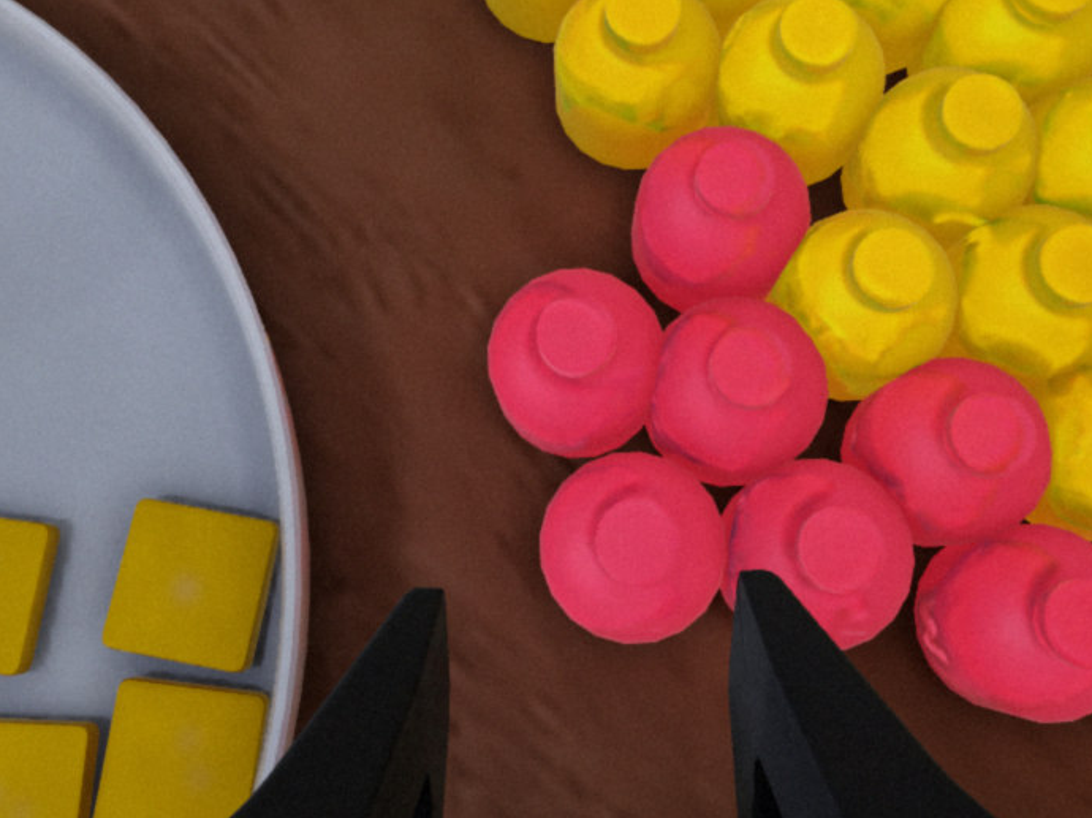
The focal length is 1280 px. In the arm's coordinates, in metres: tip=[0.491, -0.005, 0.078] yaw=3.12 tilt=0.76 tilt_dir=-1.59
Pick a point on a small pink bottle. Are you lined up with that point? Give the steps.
Small pink bottle: at (605, 350)
Where the gripper would land if it went straight down: (584, 618)
Gap right in the image ≈ 0.003 m
Gap up in the image ≈ 0.037 m
Image right, in the arm's axes = (cos(yaw), sin(yaw)) = (cos(3.12), sin(3.12)) = (-1.000, 0.022)
Image up, in the arm's axes = (-sin(yaw), cos(yaw)) = (-0.022, -1.000)
Move = gap right × image right + gap up × image up = 0.003 × (-1.000, 0.022) + 0.037 × (-0.022, -1.000) = (-0.004, -0.037) m
Target = tip + move = (0.491, -0.005) + (-0.004, -0.037) = (0.487, -0.042) m
Length of the move = √((-0.004)² + (-0.037)²) = 0.037 m
Lined up (within 0.02 m)? 0.037 ≥ 0.02, so no
